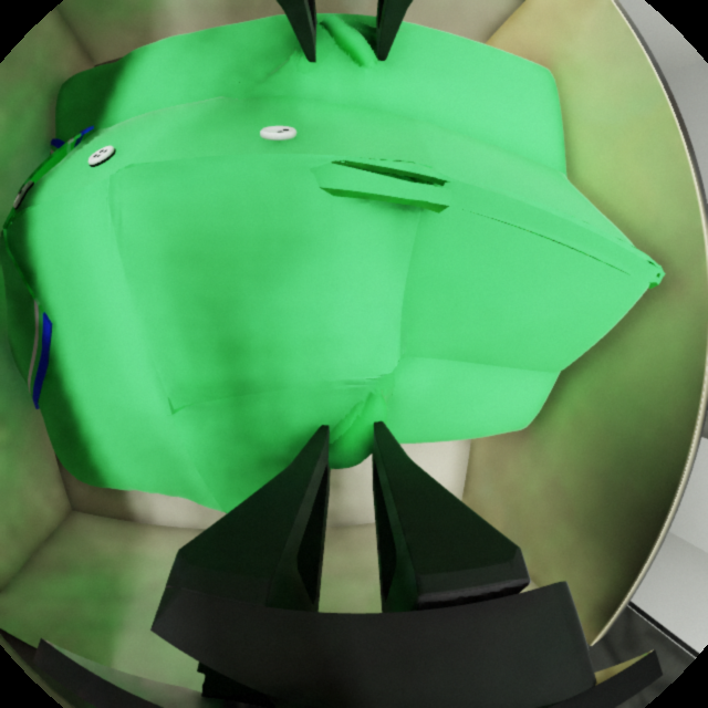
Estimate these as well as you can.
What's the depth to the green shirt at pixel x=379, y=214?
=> 80 mm.
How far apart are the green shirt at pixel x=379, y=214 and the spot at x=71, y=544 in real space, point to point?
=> 268 mm.
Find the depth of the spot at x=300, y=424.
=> 112 mm.
